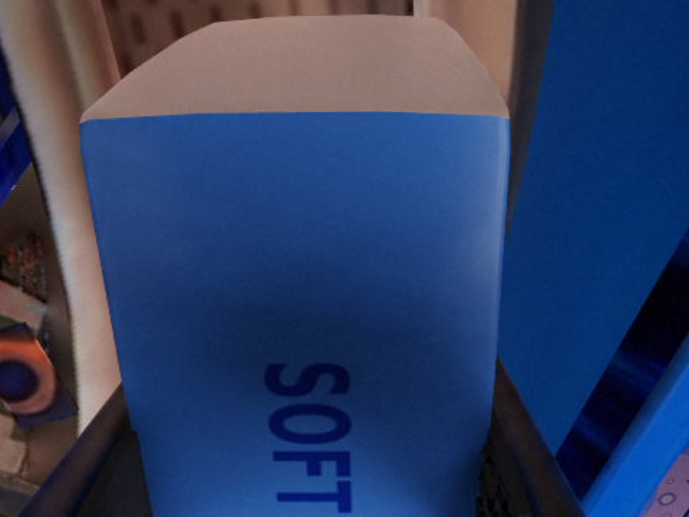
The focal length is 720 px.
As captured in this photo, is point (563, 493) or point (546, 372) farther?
point (546, 372)

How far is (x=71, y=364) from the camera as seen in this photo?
124.5cm

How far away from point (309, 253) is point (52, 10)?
0.178m

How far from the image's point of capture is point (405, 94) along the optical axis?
0.304 feet

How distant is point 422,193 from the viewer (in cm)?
9.2

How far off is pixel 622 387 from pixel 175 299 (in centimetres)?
21.8

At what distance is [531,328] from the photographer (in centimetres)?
41.0

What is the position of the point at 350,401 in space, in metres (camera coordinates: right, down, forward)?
(0.001, 0.021, 0.107)

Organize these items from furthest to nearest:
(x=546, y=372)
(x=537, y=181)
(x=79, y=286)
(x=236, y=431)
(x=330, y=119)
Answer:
(x=537, y=181) → (x=546, y=372) → (x=79, y=286) → (x=236, y=431) → (x=330, y=119)

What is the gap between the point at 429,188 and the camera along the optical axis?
0.092 m

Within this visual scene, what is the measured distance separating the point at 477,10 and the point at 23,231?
1.027m

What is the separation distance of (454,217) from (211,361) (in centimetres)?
4.1

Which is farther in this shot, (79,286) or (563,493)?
(79,286)

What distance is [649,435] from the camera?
0.853 ft

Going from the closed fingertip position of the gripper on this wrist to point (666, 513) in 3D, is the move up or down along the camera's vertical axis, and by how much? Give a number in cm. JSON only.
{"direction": "down", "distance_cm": 22.2}

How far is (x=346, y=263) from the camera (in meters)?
0.096

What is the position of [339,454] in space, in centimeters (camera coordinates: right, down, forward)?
(-0.1, 3.1, 11.2)

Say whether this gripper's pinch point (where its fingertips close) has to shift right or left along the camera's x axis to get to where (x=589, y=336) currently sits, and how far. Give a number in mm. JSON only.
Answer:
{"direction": "right", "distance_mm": 123}

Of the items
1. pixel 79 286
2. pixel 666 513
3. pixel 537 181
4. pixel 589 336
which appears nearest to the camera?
pixel 79 286

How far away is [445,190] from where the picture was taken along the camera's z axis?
0.301 feet

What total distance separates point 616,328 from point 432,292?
253mm

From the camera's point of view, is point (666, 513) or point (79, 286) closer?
point (79, 286)

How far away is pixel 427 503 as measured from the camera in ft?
0.383

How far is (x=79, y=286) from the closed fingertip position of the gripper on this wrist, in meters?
0.178

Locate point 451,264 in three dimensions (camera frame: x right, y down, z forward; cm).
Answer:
(1.4, 0.1, 9.7)

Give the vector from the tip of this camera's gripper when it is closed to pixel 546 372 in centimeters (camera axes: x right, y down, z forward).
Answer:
(11.2, 3.2, 23.8)
